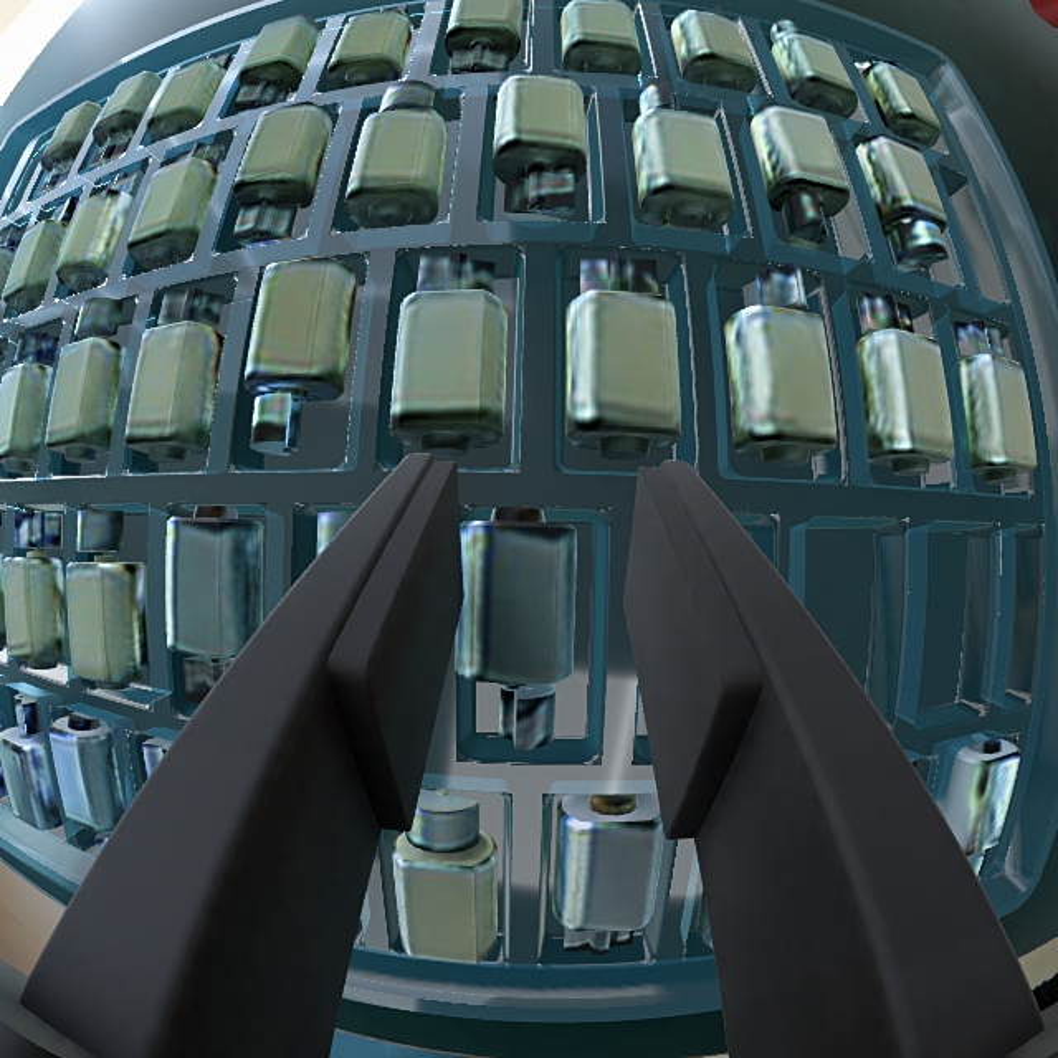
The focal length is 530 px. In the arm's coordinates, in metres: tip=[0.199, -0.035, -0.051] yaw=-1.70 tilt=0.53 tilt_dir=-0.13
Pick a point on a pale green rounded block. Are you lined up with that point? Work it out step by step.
Pale green rounded block: pixel (723, 65)
Spot straight below the gripper: (545, 537)
Error right in the image ≈ 0.043 m
Error up in the image ≈ 0.118 m
Image right, in the arm's axes = (cos(yaw), sin(yaw)) = (cos(-1.70), sin(-1.70)) = (-0.129, -0.992)
Image up, in the arm's axes = (-sin(yaw), cos(yaw)) = (0.992, -0.129)
Move = error right × image right + error up × image up = 0.043 × (-0.129, -0.992) + 0.118 × (0.992, -0.129) = (0.112, -0.058) m
Goal = tip + move = (0.199, -0.035) + (0.112, -0.058) = (0.311, -0.093) m
Length of the move = √(0.112² + (-0.058)²) = 0.126 m
Lined up (within 0.02 m)? 0.126 ≥ 0.02, so no
